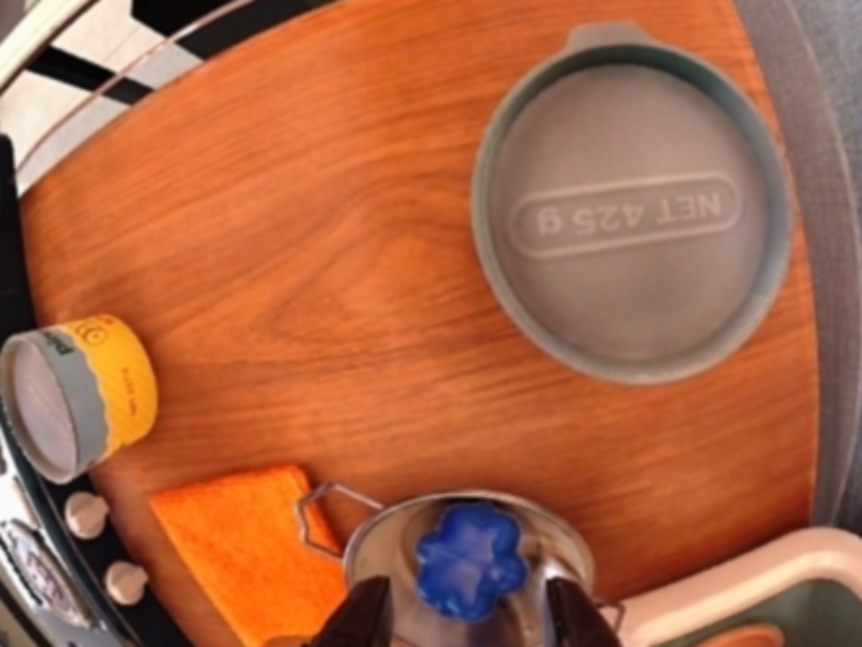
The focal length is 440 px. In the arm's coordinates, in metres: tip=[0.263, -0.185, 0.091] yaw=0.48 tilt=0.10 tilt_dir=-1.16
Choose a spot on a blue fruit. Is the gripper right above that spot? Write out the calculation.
Blue fruit: pixel (480, 546)
Going straight down, the gripper lands at: (470, 543)
Gap right in the picture ~ 0.005 m
Gap up in the picture ~ 0.018 m
Picture right, in the arm's axes = (cos(yaw), sin(yaw)) = (cos(0.48), sin(0.48)) = (0.887, 0.462)
Picture up, in the arm's axes = (-sin(yaw), cos(yaw)) = (-0.462, 0.887)
Move = gap right * picture right + gap up * picture up = 0.005 * (0.887, 0.462) + 0.018 * (-0.462, 0.887) = (-0.004, 0.018) m
Goal = tip + move = (0.263, -0.185) + (-0.004, 0.018) = (0.259, -0.167) m
Distance to move = sqrt((-0.004)**2 + 0.018**2) = 0.018 m
Lined up (within 0.02 m)? 0.018 < 0.02, so yes
